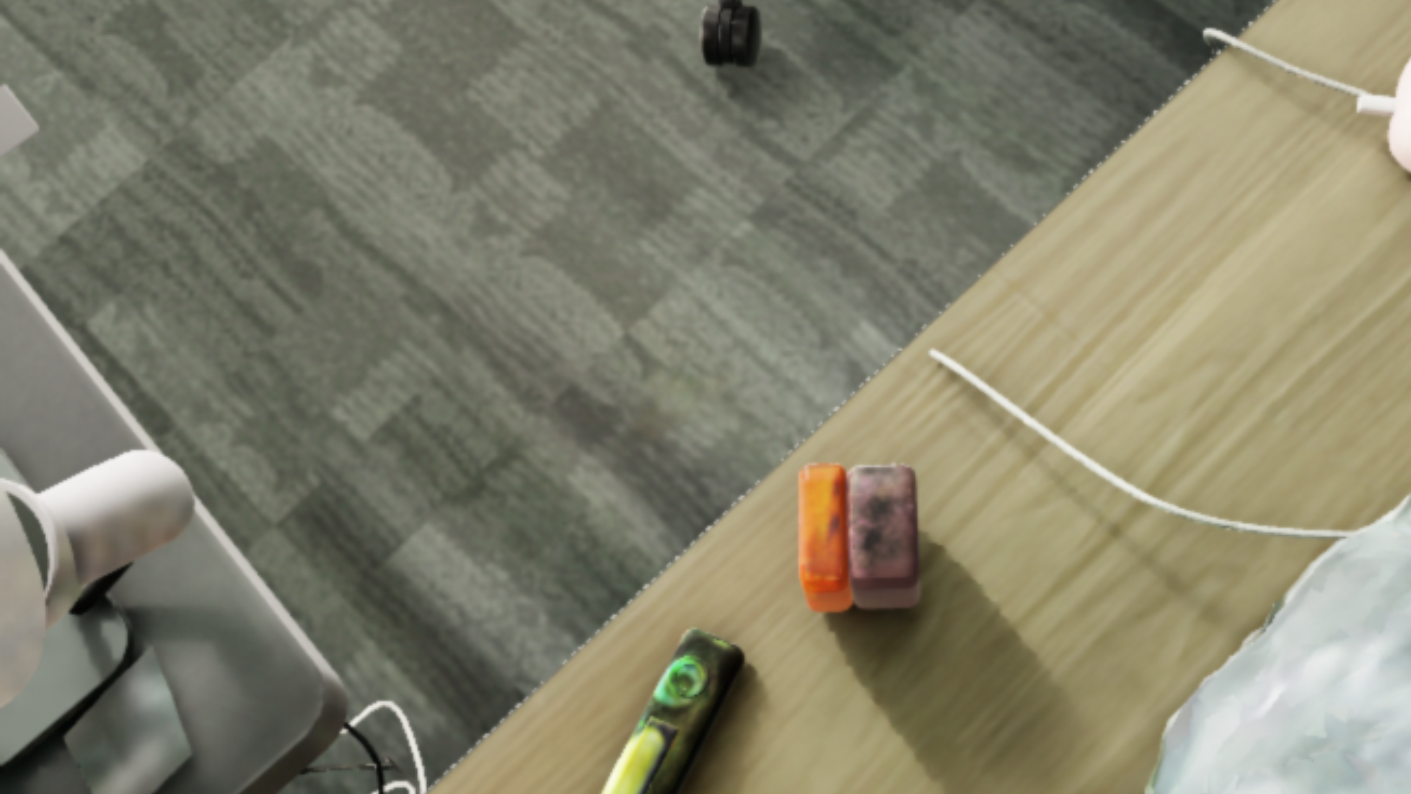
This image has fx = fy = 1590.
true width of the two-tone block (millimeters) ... 42
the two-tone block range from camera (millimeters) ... 567
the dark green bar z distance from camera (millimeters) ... 590
